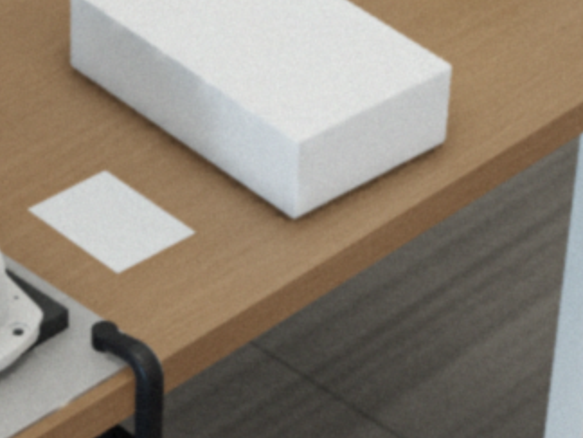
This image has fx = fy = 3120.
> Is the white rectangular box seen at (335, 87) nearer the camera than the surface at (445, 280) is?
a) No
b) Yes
b
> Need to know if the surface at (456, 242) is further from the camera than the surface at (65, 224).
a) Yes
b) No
a
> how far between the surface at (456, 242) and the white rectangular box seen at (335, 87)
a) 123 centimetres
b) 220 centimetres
a
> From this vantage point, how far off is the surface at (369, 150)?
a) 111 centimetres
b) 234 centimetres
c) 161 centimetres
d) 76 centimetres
b
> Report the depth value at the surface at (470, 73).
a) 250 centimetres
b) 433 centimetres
a
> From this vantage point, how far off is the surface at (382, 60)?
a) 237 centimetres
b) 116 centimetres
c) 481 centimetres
a
